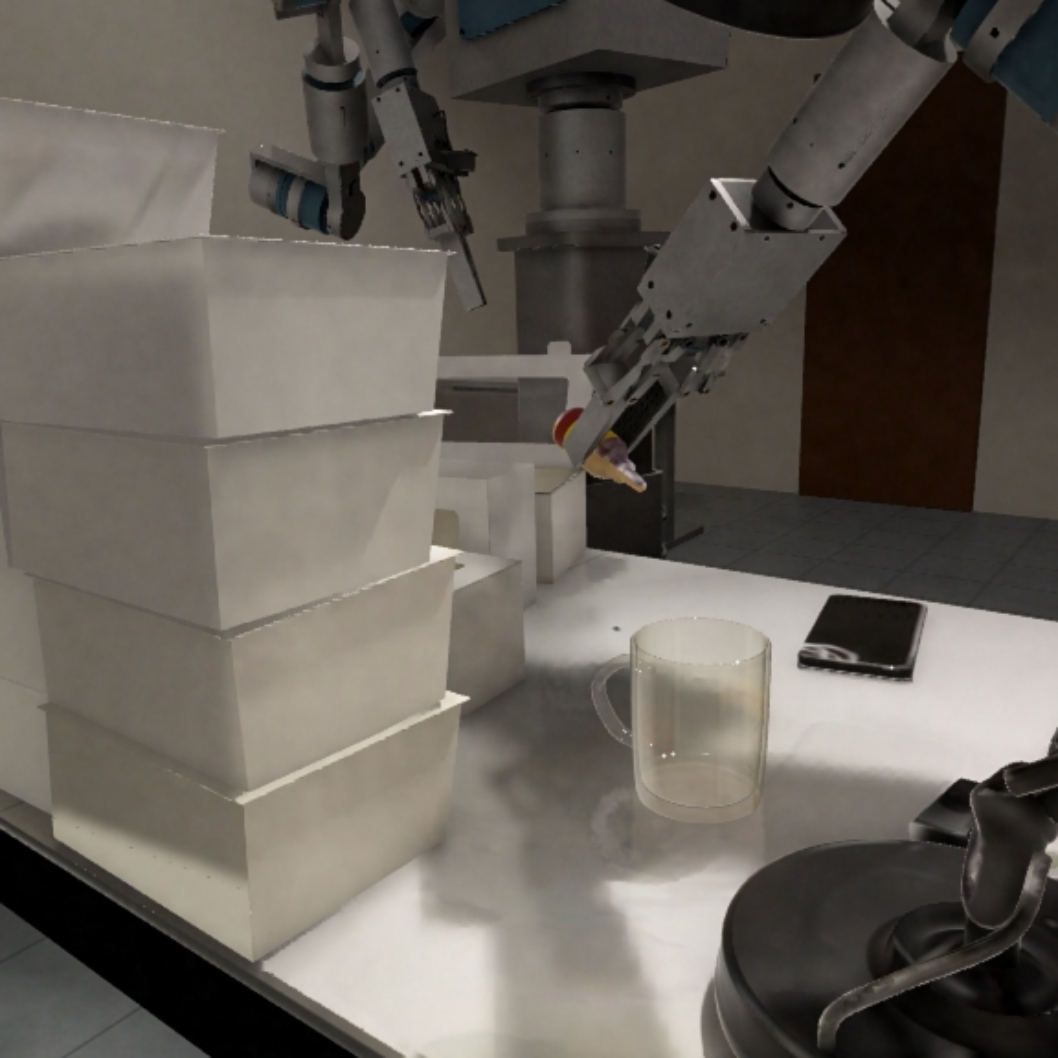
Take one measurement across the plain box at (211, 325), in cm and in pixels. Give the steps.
True size ≈ 7.1 cm
Opposite edges: (204, 437), (218, 235)
Apparent size = sqrt((218 - 204)^2 + (437 - 235)^2) = 202 px
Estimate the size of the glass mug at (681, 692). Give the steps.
True size ≈ 10.6 cm
Opposite edges: (681, 619), (681, 821)
Apparent size = 821 - 619 = 202 px
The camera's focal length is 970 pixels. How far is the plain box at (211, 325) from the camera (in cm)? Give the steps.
Distance = focal length * true size / apparent size = 970 * 7.1 / 202 = 34.1 cm
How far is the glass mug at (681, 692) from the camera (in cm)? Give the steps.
Distance = focal length * true size / apparent size = 970 * 10.6 / 202 = 50.9 cm
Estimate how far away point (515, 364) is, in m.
1.019
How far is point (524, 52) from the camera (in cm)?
100.8
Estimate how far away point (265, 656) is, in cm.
38.3
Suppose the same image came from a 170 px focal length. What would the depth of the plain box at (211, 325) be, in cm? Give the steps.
Distance = focal length * true size / apparent size = 170 * 7.1 / 202 = 6.0 cm
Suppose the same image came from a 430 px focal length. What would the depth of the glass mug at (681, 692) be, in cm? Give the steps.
Distance = focal length * true size / apparent size = 430 * 10.6 / 202 = 22.6 cm
